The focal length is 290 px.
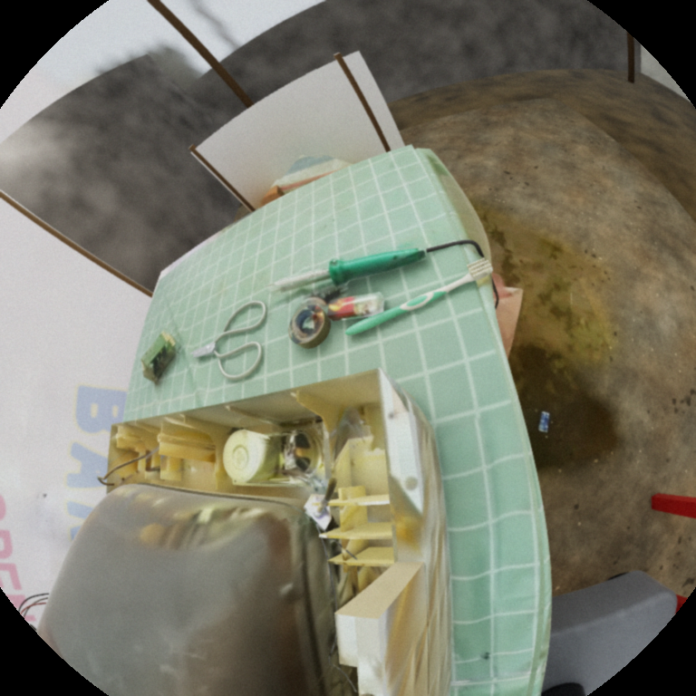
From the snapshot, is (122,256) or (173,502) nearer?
(173,502)

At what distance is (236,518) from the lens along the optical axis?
0.198 m

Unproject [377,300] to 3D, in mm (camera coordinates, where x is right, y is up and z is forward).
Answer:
(35, 57, 342)

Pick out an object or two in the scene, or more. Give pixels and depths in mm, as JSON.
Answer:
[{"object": "brown ring", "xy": [314, 329], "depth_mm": 383}, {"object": "green circuit board", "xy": [168, 344], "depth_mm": 530}, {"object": "metal scissors", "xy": [203, 352], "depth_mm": 478}, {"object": "green soldering iron", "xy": [393, 261], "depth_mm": 349}]

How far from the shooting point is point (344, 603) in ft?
0.637

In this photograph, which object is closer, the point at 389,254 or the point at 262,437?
the point at 262,437

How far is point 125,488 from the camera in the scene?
29.5 cm

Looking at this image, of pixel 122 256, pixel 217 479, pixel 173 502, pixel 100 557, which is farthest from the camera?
pixel 122 256

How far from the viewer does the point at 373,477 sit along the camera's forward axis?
0.266 metres

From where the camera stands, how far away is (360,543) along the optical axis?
0.225 metres

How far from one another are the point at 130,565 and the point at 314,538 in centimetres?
16.3

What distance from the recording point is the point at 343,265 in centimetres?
36.5

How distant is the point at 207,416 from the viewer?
1.015 feet

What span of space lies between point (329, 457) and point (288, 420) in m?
0.072

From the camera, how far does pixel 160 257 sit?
1447mm

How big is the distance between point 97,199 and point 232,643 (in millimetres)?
1881

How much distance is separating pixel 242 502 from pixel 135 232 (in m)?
1.742

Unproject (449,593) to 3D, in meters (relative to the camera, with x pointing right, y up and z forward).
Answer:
(0.092, -0.224, 0.188)
